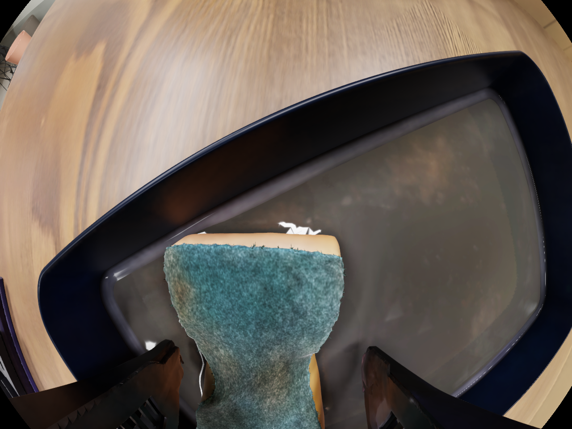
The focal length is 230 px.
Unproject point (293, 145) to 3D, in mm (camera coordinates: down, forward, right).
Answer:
(-20, 63, 2)

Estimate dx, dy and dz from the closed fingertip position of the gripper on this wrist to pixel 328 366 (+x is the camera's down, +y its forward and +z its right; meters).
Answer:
(0.011, 0.009, 0.024)

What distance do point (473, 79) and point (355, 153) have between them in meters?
0.069

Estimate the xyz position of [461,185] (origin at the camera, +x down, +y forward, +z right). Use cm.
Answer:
(-1.4, 8.5, 8.2)

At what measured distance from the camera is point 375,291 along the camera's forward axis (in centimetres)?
8.5

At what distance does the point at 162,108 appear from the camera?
91 mm

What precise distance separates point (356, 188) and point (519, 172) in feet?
0.377

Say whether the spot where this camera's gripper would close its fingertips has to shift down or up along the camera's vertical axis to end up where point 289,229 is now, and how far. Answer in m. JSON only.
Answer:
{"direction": "up", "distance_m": 0.051}

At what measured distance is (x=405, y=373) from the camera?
51 millimetres

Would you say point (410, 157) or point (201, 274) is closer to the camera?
point (201, 274)

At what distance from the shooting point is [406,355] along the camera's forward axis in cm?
8.5

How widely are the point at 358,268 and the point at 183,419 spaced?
121mm

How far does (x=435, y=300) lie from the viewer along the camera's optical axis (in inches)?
3.36

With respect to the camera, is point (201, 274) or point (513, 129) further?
point (513, 129)

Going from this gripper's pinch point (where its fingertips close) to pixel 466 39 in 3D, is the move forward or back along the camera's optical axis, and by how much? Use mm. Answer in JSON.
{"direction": "forward", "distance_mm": 17}

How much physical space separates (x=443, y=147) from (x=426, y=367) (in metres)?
0.111

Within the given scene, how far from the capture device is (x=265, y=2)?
3.56 inches

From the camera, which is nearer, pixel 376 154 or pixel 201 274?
pixel 201 274

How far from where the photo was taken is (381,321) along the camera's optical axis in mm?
85

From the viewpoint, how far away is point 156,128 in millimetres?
91

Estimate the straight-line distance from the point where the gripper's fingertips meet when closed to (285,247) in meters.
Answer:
0.050

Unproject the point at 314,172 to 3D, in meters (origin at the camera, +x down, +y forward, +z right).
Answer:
(-0.015, 0.083, 0.010)

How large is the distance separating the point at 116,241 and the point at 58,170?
0.316 ft

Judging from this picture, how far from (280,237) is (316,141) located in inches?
1.26

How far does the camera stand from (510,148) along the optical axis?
85 millimetres
